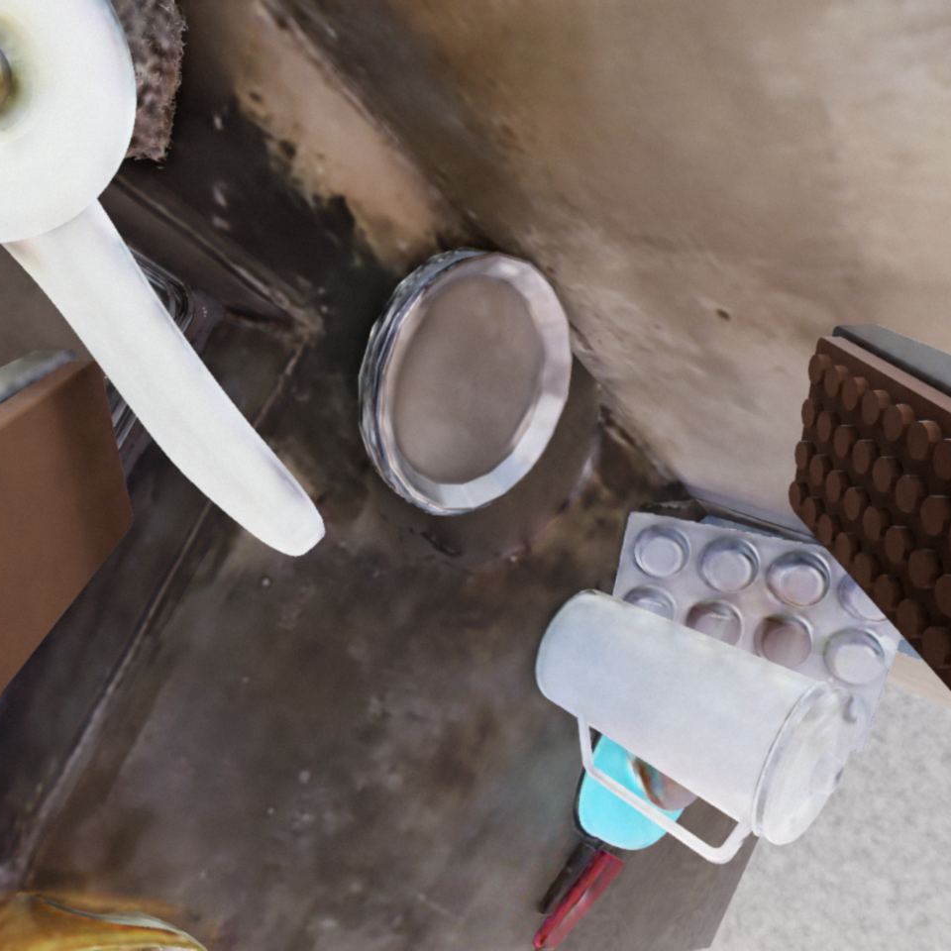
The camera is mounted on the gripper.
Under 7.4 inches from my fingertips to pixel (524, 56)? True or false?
False.
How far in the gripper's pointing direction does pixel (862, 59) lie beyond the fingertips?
26.0 centimeters.
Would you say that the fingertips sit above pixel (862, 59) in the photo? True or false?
False.
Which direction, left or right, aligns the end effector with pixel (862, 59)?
Right.
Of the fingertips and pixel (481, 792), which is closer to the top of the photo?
The fingertips.
